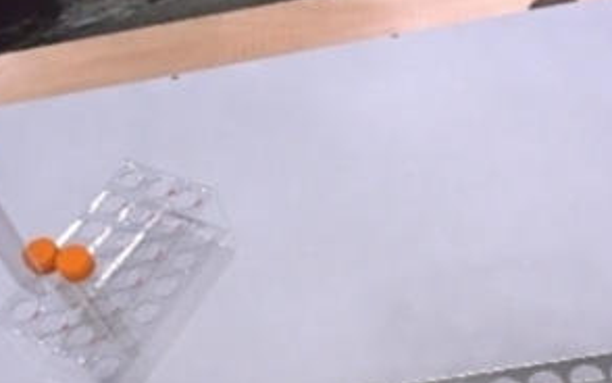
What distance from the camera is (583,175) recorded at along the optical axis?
0.661m

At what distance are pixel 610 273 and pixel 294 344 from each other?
8.99 inches

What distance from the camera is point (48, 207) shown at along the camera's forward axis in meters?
0.731

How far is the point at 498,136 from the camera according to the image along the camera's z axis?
701 mm

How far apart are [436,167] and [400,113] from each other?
0.221 feet

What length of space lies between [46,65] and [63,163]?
161 millimetres

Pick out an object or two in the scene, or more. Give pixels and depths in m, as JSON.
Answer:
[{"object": "clear plastic tube rack", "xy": [163, 271], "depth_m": 0.629}]

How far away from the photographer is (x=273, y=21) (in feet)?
2.849

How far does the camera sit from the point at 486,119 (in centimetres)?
71.4

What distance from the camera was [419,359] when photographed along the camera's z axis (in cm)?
58.4

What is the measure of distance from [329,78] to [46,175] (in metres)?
0.253

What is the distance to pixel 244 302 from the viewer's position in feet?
2.095

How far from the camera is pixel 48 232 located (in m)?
0.713

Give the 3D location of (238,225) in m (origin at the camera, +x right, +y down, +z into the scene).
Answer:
(-0.052, 0.027, 0.686)

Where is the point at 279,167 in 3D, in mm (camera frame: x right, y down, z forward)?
(-20, -19, 718)
